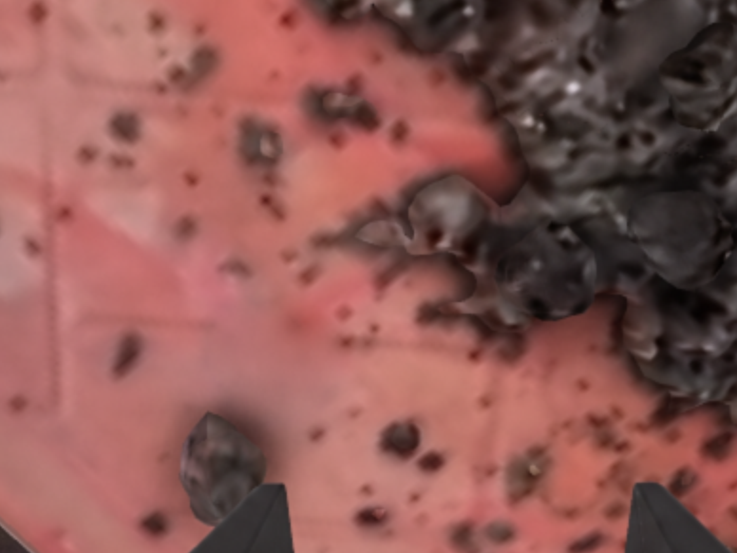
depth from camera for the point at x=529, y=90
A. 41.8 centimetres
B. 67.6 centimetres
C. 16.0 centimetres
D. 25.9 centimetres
C. 16.0 centimetres
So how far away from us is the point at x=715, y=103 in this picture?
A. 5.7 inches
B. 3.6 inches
A. 5.7 inches
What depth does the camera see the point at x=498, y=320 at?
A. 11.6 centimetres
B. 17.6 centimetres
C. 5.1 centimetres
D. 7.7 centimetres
B. 17.6 centimetres
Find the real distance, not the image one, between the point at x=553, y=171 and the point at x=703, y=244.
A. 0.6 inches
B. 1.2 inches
B. 1.2 inches
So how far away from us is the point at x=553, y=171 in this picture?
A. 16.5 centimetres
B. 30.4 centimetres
A. 16.5 centimetres
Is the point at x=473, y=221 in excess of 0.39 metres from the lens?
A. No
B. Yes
A. No
